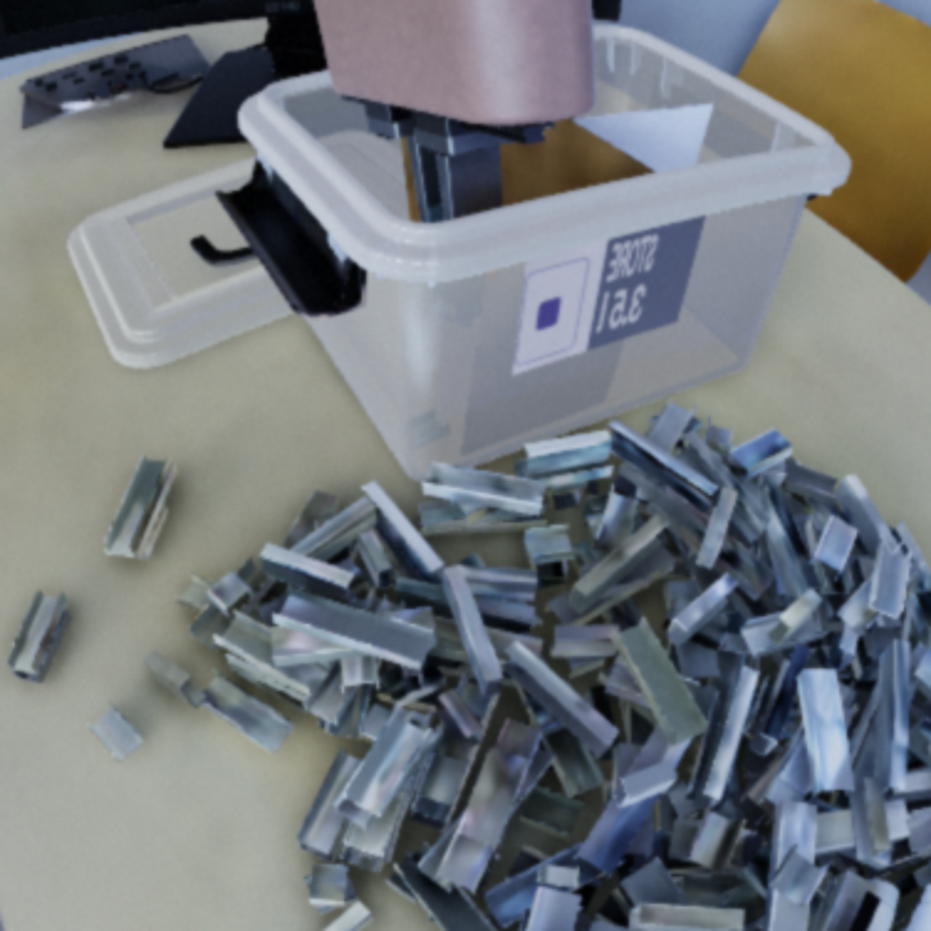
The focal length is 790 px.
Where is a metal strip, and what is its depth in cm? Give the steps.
Location: (511, 491)
Endpoints: (426, 477), (541, 499)
Apparent span = √((541 − 426)² + (499 − 477)²) = 117 px
Physical span ≈ 4.6 cm
Depth = focal length × physical span / apparent span = 790 × 4.6 / 117 = 31.1 cm
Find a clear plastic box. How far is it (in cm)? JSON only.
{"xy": [484, 313], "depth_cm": 27.1}
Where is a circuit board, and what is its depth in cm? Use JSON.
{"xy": [100, 73], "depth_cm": 68.0}
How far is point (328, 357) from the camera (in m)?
0.394
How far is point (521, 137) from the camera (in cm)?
20.1
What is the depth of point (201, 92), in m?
0.610
